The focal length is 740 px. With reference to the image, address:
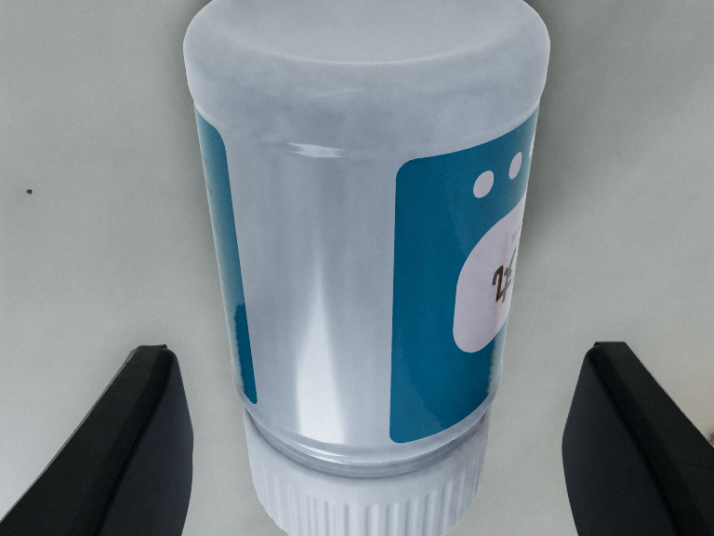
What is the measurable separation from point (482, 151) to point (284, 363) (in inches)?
1.28

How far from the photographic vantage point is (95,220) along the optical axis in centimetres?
10.2

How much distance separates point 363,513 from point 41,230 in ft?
0.190

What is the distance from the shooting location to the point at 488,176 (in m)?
0.070

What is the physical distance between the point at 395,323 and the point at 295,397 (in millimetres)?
17

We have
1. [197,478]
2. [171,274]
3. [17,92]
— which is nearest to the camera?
[17,92]

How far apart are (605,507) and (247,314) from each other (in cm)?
5.0

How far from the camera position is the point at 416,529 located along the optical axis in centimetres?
9.9

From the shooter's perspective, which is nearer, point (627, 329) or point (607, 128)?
point (607, 128)

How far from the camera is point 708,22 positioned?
106 millimetres

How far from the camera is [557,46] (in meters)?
0.103

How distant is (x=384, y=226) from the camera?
0.225 ft

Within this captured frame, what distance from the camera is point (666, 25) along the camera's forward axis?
0.342ft

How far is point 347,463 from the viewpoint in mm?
91

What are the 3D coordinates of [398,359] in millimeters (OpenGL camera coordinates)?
(4, -10, -79)

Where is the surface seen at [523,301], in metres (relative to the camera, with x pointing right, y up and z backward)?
(0.029, -0.006, -0.130)

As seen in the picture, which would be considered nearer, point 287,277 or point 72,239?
point 287,277
